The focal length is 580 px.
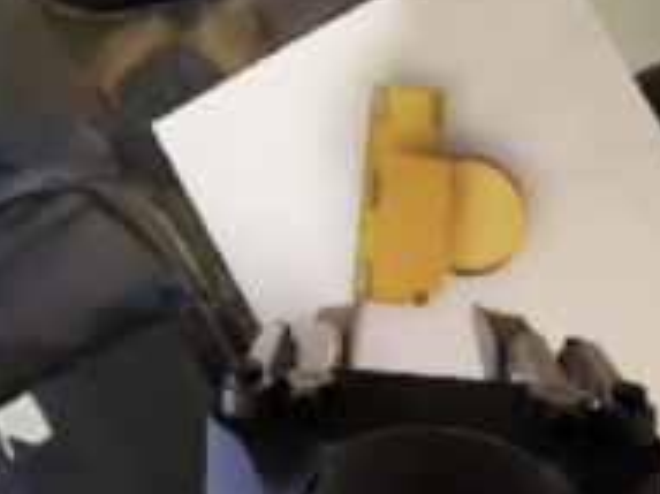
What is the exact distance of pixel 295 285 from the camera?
28.2 cm

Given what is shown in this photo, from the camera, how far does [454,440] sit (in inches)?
3.71

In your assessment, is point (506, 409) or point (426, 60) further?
point (426, 60)

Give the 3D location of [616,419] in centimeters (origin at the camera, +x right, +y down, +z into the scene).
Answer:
(5.6, 3.1, 11.7)

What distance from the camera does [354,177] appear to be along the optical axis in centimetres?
27.4

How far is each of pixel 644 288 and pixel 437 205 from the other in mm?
105

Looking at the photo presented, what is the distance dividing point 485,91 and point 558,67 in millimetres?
37

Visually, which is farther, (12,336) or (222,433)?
(12,336)

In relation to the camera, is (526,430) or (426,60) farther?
(426,60)

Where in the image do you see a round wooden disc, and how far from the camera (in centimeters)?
(485, 219), 26.6 centimeters

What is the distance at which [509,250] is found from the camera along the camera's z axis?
26.8cm

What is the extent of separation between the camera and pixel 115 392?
0.26 m

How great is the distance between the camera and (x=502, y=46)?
0.26 meters

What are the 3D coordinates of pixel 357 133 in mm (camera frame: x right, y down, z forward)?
(15, -58, 271)

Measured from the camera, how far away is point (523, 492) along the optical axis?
8.6 centimetres

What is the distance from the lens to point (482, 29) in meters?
0.26

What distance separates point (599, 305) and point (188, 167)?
204 mm

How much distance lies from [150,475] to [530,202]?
0.664 ft
